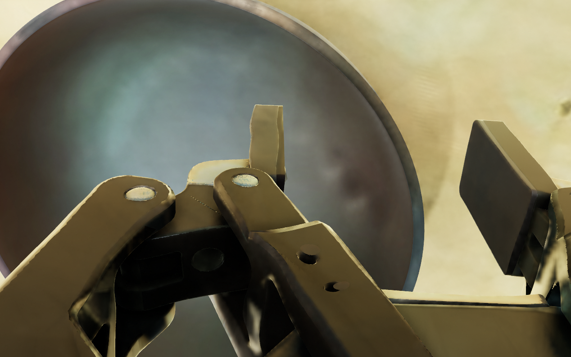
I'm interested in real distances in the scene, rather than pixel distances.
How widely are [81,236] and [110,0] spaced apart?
0.130 metres

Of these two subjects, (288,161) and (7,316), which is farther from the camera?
(288,161)

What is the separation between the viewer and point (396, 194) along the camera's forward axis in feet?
0.804

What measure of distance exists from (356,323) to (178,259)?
4.7 centimetres

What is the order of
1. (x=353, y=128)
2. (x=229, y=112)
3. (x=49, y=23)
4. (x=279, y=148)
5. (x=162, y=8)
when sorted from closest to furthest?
(x=279, y=148), (x=49, y=23), (x=162, y=8), (x=353, y=128), (x=229, y=112)

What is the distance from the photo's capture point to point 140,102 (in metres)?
0.285

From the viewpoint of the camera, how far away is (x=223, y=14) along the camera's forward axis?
9.68 inches

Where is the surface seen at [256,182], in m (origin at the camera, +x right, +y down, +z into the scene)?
(-0.005, 0.001, 0.120)

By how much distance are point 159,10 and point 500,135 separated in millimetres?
141

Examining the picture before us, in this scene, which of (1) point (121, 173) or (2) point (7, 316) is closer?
(2) point (7, 316)

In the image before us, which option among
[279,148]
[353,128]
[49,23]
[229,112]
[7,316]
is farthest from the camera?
[229,112]

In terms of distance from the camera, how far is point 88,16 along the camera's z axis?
8.94 inches

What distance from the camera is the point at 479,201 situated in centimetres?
15.9

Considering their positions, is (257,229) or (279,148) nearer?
(257,229)

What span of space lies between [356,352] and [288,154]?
211 millimetres

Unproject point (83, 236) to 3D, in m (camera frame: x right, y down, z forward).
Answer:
(-0.031, 0.009, 0.102)

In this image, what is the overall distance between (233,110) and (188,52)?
0.031 metres

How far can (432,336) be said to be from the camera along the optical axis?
0.296 ft

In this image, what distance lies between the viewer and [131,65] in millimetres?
272

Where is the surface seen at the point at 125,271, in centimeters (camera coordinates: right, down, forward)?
(-2.8, 1.6, 11.7)

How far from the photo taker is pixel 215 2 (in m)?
0.230

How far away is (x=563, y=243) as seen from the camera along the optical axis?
10.6cm

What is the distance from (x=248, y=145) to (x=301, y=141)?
2.5 centimetres
